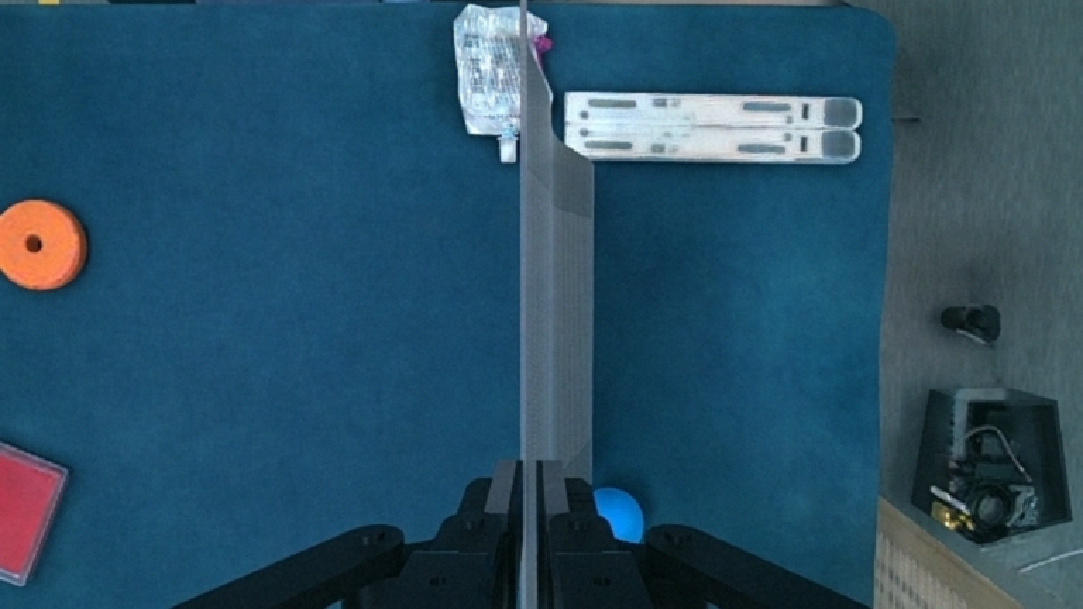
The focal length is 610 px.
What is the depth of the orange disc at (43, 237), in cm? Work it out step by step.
True size ≈ 8.6 cm
Edges: (43, 200), (43, 288)
Size in pixels = 288 − 200 = 88 px
Depth = focal length × true size ÷ size in pixels = 610 × 8.6 ÷ 88 = 59.6 cm
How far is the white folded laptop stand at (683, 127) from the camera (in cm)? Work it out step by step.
True size ≈ 26.9 cm
Edges: (565, 125), (851, 130)
Size in pixels = √((851 − 565)² + (130 − 125)²) = 286 px
Depth = focal length × true size ÷ size in pixels = 610 × 26.9 ÷ 286 = 57.4 cm
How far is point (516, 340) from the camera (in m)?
0.605
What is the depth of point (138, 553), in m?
0.625
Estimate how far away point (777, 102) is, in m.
0.570
